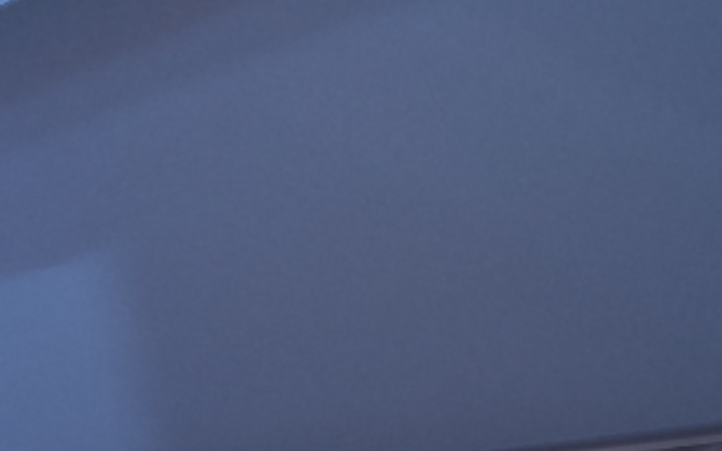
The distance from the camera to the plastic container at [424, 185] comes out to 22 cm.
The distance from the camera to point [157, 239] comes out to 26 cm.
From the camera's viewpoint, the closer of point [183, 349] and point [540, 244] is point [540, 244].
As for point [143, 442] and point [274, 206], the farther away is point [143, 442].
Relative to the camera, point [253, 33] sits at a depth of 23 cm.
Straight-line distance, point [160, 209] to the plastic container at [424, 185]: 6 cm.
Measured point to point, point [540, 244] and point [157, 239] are 8 cm apart.
